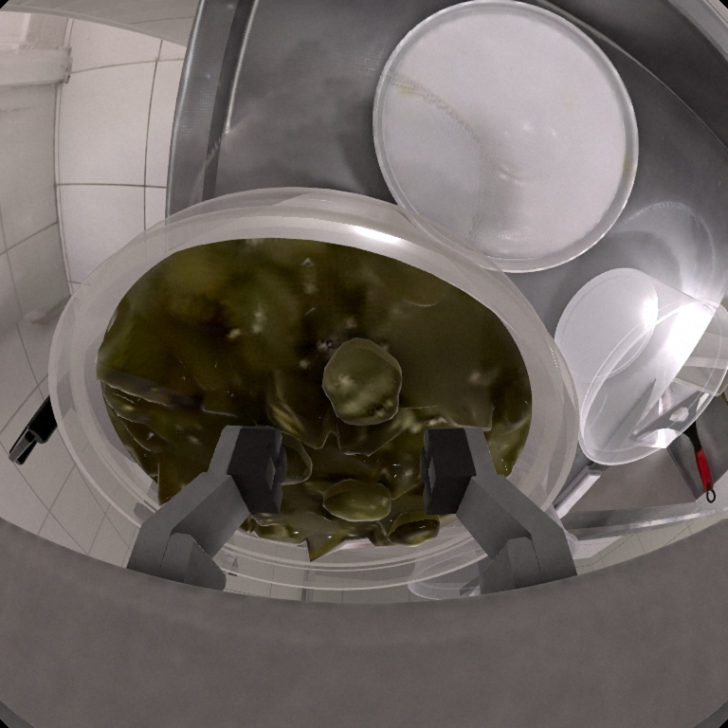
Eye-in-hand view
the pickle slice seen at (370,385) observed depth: 3.9 inches
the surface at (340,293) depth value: 3.6 inches
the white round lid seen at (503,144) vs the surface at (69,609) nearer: the surface at (69,609)
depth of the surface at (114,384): 3.8 inches
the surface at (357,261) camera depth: 3.4 inches
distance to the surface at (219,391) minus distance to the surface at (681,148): -1.8 inches
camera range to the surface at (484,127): 6.8 inches
